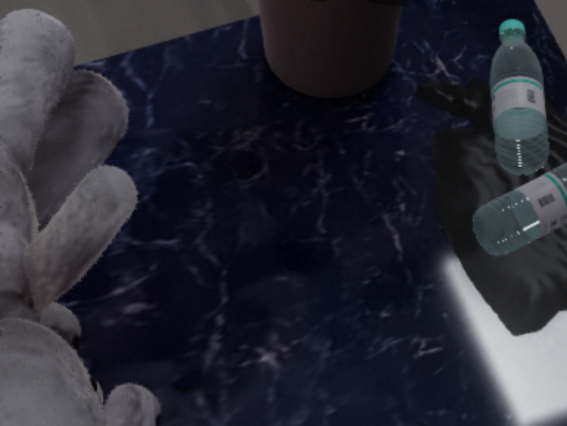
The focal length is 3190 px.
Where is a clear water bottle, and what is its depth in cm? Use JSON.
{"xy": [555, 193], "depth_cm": 369.6}
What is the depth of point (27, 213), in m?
3.53
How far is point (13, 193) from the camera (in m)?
3.53
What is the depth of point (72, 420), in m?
3.37
